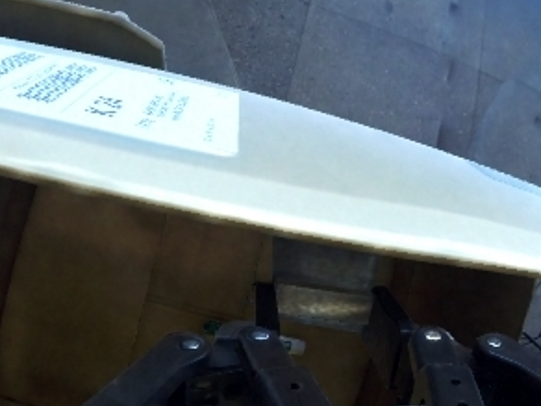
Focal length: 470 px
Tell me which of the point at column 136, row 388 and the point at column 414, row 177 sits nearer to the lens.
the point at column 136, row 388
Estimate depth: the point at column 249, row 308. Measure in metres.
0.526 m
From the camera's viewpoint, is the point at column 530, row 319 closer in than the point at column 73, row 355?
no
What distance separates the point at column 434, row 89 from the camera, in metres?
1.396 m
